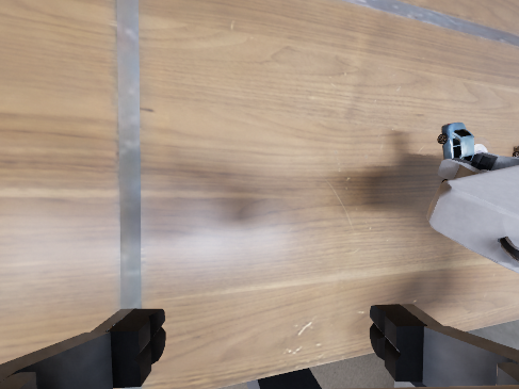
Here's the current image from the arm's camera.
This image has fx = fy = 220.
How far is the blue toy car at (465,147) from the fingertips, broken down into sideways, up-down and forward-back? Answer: Right by 7.7 in, up by 3.9 in, forward by 5.3 in
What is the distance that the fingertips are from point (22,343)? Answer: 10.2 in
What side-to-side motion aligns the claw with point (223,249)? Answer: Left by 1.9 in
